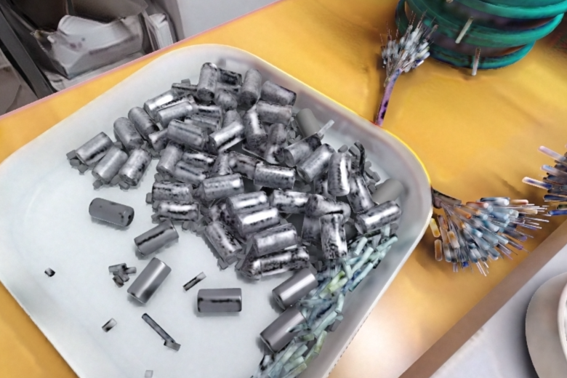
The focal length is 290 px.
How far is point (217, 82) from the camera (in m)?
0.141
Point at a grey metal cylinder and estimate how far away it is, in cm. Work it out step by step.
Position in the image: (216, 190)
Opposite edges: (202, 190), (243, 183)
Apparent size = √((243 - 202)² + (190 - 183)²) = 42 px
Real size ≈ 1.6 cm
Depth = focal length · real size / apparent size = 290 · 1.6 / 42 = 11.0 cm
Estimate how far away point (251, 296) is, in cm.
10.8
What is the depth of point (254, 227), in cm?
10.5
